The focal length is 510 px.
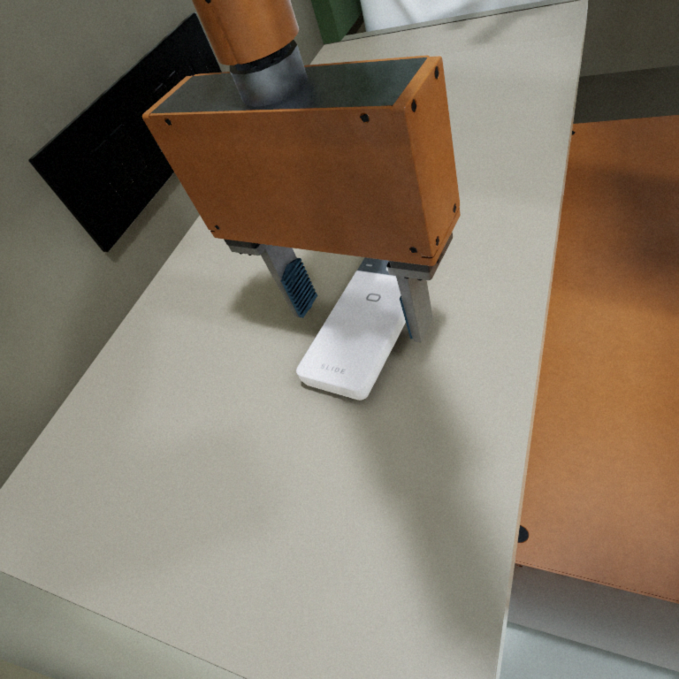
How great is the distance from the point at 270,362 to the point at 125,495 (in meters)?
0.141

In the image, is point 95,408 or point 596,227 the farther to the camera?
point 596,227

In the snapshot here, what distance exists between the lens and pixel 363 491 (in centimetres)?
31.4

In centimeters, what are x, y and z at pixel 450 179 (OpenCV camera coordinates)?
(5.7, -8.2, 26.0)

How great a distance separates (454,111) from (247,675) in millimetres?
553

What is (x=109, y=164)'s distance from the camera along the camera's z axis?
1.491 feet

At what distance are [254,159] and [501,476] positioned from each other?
0.224m

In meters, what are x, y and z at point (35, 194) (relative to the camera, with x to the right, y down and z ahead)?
(-0.242, -0.116, 0.406)

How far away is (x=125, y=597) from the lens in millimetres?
314

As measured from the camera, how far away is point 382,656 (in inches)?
10.06

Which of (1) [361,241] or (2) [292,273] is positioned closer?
(1) [361,241]

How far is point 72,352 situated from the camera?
0.447m

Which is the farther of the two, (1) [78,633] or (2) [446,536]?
(1) [78,633]

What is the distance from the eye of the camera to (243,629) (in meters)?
0.282

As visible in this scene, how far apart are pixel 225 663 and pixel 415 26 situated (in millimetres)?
813

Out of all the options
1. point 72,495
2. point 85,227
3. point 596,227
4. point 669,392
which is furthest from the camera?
point 596,227

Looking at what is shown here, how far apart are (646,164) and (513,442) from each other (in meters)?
0.443

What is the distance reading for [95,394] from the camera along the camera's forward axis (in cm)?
43.8

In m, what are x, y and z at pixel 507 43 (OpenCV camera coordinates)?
(0.210, -0.370, 0.636)

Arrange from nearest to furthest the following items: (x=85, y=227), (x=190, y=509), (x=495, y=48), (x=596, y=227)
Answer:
(x=190, y=509) < (x=85, y=227) < (x=596, y=227) < (x=495, y=48)

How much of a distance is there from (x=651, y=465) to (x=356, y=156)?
0.314 m

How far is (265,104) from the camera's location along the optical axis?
23.9 centimetres

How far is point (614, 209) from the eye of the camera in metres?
0.542
